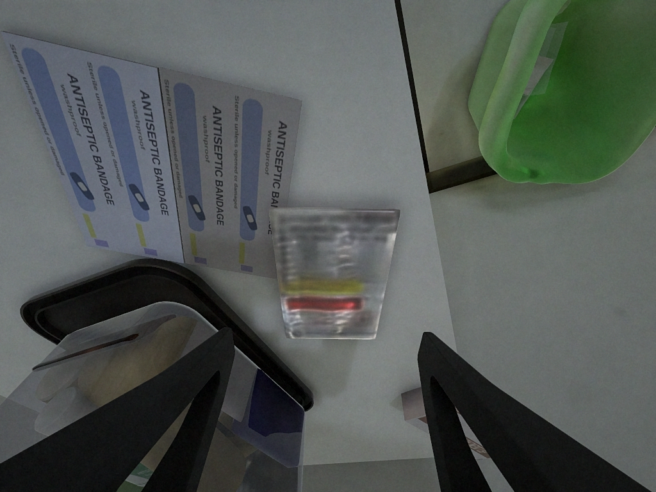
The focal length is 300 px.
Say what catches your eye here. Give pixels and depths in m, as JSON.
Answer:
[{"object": "dark blue block", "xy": [265, 398], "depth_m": 0.201}, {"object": "clear flat packet", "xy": [335, 257], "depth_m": 0.141}]

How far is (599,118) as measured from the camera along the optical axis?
1.792 ft

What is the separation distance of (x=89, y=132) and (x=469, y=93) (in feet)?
2.487

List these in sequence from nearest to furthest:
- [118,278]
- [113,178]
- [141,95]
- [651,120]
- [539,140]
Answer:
[141,95] < [113,178] < [118,278] < [651,120] < [539,140]

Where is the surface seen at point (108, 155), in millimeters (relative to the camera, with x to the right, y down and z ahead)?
(-86, -35, 117)

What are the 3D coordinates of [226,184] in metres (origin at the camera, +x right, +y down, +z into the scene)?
(-0.042, -0.025, 0.123)

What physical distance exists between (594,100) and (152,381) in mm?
782

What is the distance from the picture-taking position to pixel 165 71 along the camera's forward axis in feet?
0.320

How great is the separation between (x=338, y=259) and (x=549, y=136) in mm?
707

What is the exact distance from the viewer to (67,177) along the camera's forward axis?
0.124m

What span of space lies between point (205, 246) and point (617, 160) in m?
0.680

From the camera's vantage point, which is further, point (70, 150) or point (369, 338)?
point (369, 338)

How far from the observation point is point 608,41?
526 mm

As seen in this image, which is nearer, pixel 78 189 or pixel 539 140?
pixel 78 189

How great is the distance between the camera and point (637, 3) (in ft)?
1.520

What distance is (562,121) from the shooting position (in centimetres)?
61.8

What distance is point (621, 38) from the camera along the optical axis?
50.6 cm

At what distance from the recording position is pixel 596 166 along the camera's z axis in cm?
53.1
